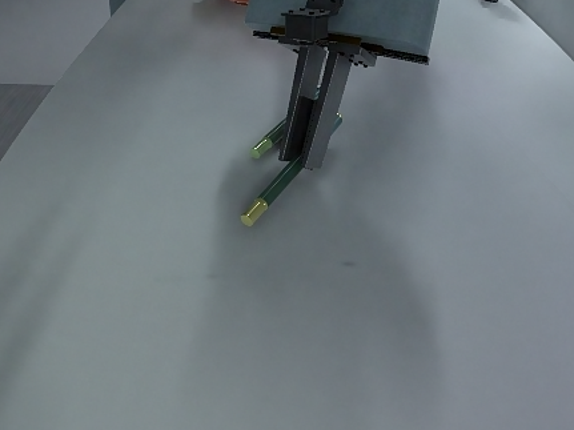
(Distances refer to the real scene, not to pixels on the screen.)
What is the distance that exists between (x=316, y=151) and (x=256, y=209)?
69mm

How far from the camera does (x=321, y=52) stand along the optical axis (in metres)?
0.323

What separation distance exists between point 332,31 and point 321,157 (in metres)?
0.099

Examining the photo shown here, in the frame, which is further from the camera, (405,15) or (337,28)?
(337,28)

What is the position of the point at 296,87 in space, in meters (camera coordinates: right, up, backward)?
(0.008, 0.097, -0.312)

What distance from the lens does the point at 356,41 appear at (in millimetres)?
284

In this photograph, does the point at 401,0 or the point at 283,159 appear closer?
the point at 401,0

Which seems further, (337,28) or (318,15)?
(337,28)

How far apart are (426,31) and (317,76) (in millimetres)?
99

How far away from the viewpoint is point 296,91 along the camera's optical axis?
12.29 inches

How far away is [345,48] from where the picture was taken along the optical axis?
287 mm

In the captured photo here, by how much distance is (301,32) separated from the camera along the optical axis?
267 millimetres

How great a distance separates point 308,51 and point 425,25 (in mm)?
91

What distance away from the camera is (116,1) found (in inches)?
34.86

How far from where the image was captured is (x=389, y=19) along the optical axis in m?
0.265

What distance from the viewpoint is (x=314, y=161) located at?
32.5cm

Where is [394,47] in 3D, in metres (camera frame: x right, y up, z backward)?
(0.080, 0.120, -0.285)
